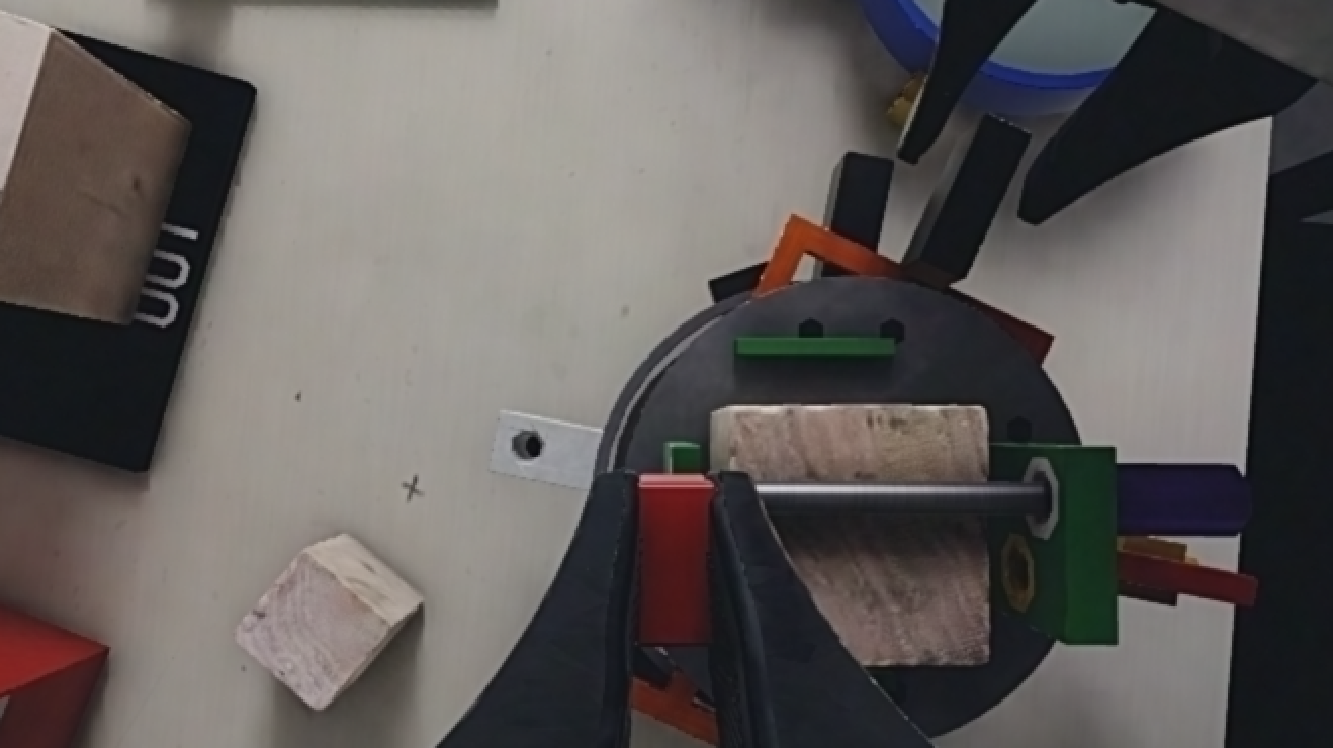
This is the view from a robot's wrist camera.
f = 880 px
- How far back from the lens is the rod at [1026, 494]? Tell me briefly.
- Close to 157 mm.
- How wide is the small wooden cube at [330, 579] from the gripper's point of view? Tell me briefly.
- Somewhere near 53 mm.
- The small wooden cube at [330, 579] from the rod at [1026, 494], distance? Tell me briefly.
- They're about 221 mm apart.
